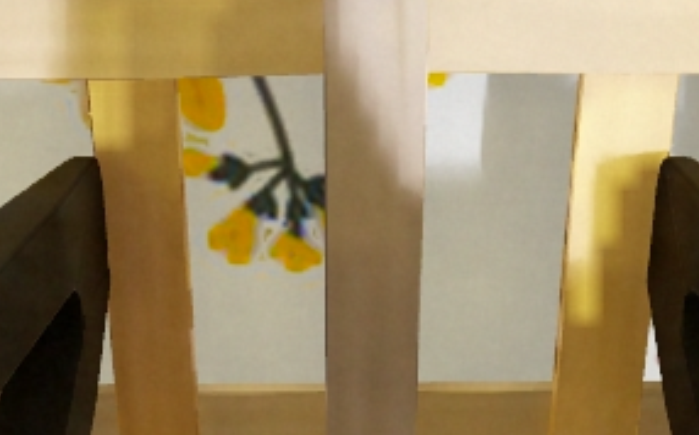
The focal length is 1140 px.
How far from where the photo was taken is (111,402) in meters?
0.133

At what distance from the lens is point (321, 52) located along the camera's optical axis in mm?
113

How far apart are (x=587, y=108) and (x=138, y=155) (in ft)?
0.154

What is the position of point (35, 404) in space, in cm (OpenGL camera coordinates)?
(-3.0, -1.8, -10.9)

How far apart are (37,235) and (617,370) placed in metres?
0.067

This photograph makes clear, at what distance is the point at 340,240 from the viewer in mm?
121

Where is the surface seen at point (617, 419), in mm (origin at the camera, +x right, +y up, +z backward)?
(31, -23, -133)

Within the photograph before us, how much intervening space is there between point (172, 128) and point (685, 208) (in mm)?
52

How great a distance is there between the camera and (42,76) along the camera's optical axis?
0.114 meters

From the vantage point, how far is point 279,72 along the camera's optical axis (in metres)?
0.114

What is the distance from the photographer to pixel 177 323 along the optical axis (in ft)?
0.418

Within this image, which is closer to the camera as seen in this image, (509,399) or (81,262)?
(81,262)

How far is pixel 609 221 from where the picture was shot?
0.402 feet

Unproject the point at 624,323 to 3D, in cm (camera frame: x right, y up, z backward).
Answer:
(3.1, -1.2, -12.8)

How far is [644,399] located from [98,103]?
70mm

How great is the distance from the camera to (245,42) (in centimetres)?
11.2

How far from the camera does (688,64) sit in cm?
11.3

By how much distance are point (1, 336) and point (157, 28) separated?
36 mm
